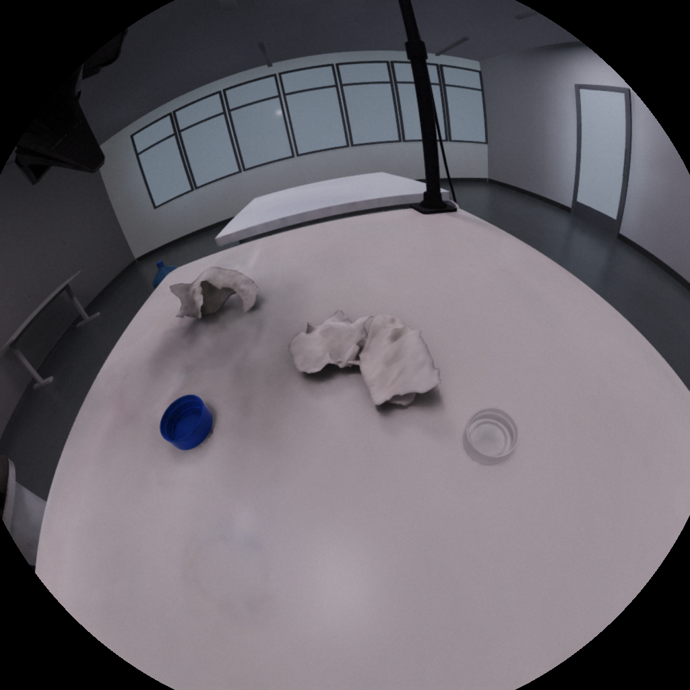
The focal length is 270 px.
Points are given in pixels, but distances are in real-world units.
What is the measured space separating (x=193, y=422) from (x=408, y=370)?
151 millimetres

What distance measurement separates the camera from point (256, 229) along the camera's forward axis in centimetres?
57.4

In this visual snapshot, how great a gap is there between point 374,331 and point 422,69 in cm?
47.5

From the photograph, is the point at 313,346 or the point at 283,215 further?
the point at 283,215

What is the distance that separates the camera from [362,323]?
0.588ft

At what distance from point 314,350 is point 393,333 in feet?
0.173

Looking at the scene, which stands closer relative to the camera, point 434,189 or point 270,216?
point 434,189

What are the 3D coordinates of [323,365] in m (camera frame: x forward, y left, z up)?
(0.166, 0.013, -0.013)

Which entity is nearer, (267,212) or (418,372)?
(418,372)

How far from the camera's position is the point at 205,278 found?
0.242 meters

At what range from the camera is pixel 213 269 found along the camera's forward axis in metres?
0.251

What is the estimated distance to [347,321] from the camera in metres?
0.209

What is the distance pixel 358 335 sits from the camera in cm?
17.6

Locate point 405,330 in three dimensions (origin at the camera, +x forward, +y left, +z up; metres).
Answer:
(0.158, -0.037, 0.009)

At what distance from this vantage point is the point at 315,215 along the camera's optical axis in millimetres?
579

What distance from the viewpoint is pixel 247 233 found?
57.5 centimetres

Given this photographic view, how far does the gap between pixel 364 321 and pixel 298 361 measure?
0.052 m
